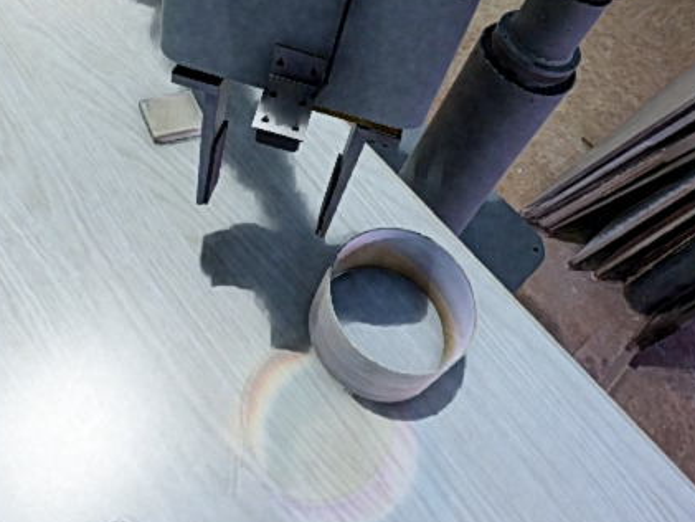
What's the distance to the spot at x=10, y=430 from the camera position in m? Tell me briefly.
It's roughly 0.383 meters from the lens.
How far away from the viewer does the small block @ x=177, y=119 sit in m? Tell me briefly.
The depth is 0.510 meters.
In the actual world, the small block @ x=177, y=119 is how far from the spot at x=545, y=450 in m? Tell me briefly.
It comes to 0.406 meters.
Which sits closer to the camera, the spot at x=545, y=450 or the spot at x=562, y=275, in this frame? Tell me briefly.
That's the spot at x=545, y=450.
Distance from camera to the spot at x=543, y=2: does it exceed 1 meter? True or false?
false
